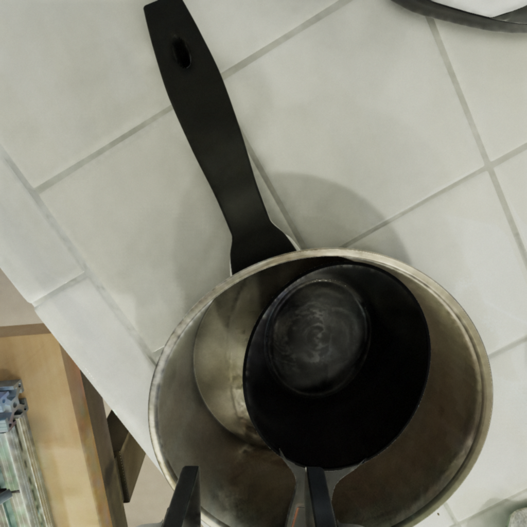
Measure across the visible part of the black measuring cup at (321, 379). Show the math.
True size ≈ 9.9 cm
Opposite edges: (260, 438), (412, 293)
Size in pixels = √((412 − 260)² + (438 − 293)²) = 210 px
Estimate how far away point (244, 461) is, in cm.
23.1
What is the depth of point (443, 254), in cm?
22.3
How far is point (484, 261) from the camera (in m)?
0.225
